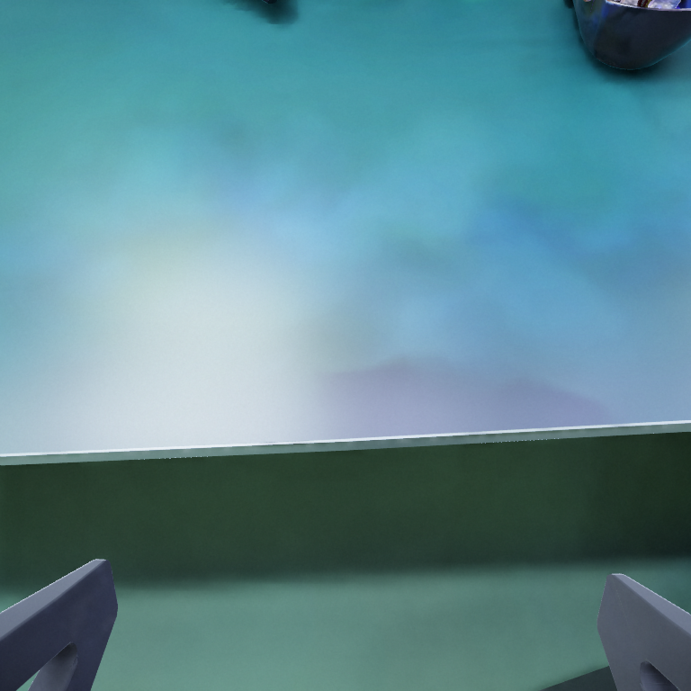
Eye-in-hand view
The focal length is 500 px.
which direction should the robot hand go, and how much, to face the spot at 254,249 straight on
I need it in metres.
0.059 m left and 0.039 m up
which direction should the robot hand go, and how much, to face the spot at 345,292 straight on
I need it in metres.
0.007 m left and 0.018 m up
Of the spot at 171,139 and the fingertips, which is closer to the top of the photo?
the spot at 171,139
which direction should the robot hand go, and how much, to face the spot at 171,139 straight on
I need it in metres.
0.118 m left and 0.101 m up
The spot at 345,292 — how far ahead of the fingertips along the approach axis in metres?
0.191 m
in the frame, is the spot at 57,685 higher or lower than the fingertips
lower
